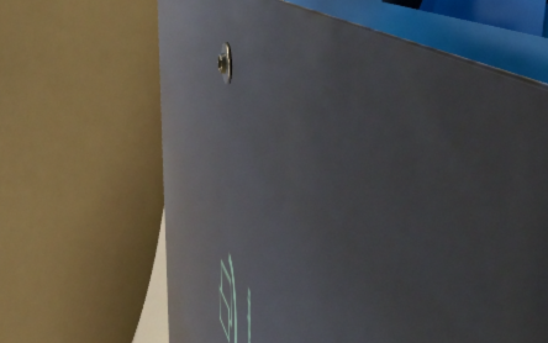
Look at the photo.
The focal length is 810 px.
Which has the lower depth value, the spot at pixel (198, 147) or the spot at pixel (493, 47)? spot at pixel (493, 47)
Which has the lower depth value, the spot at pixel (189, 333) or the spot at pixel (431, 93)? spot at pixel (431, 93)
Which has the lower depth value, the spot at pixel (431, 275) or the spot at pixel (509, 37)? spot at pixel (431, 275)
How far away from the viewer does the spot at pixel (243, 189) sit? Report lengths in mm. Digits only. 191
